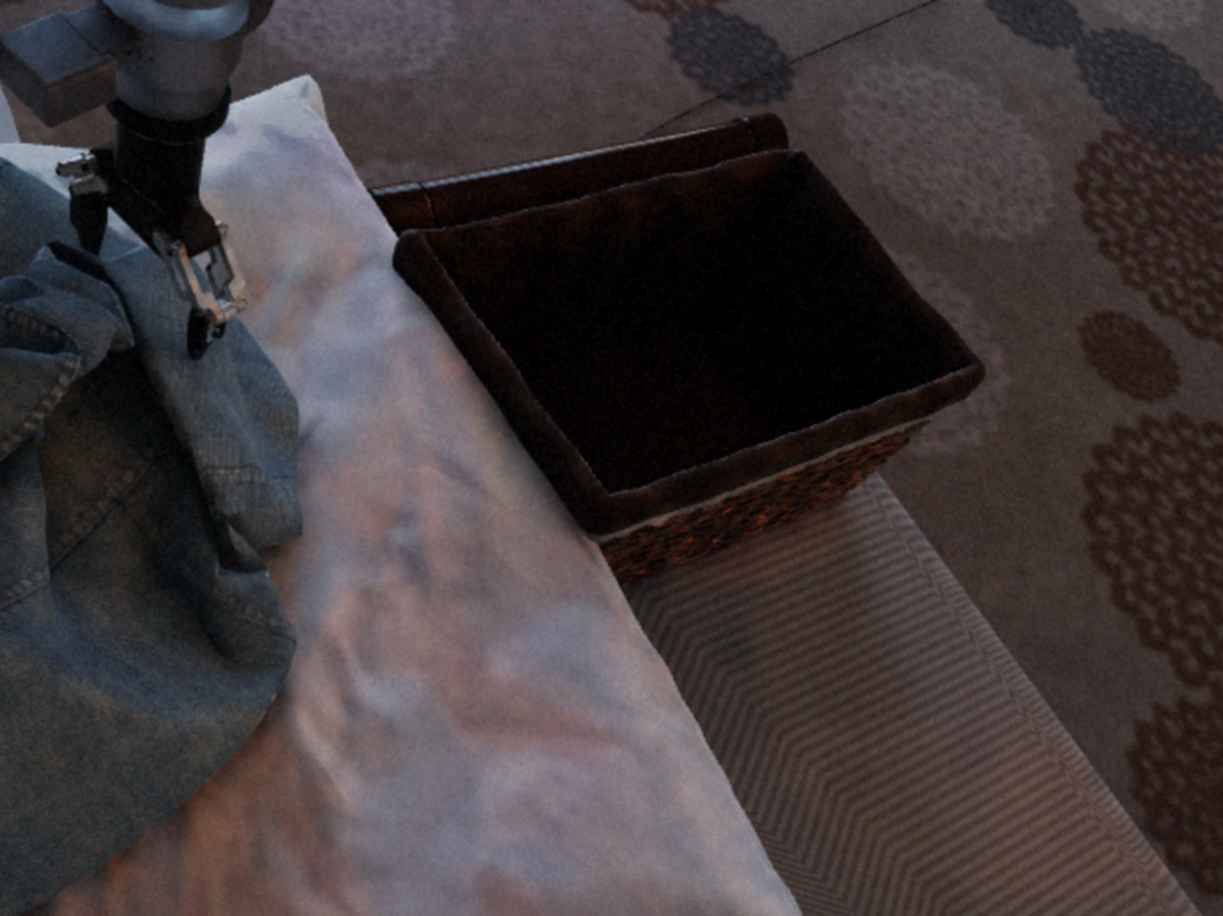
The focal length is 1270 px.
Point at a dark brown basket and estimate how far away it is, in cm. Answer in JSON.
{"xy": [739, 407], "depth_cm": 128.6}
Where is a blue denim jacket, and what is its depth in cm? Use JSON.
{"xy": [0, 711], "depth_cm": 66.2}
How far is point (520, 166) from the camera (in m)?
1.160
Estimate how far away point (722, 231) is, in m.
1.230
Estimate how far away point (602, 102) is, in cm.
215.4
